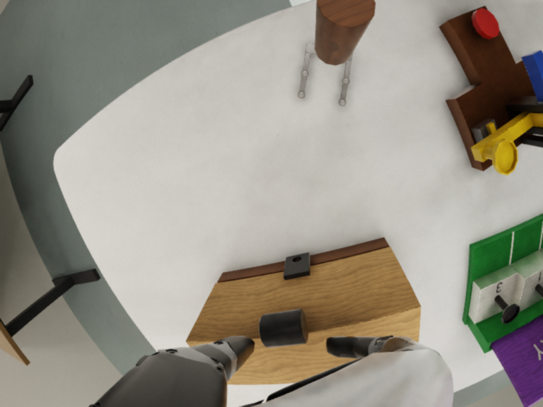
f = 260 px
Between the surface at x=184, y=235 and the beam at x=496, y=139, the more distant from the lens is the surface at x=184, y=235.
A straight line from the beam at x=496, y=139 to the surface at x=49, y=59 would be 181.1cm long.
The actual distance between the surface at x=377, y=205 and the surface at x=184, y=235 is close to 18.8cm.
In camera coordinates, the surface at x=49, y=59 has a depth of 89.7cm.
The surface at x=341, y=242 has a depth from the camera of 22.6cm.
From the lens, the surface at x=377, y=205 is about 21.1cm away.
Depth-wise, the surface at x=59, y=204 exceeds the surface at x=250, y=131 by 94.9cm.
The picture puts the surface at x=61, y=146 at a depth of 24.4cm.
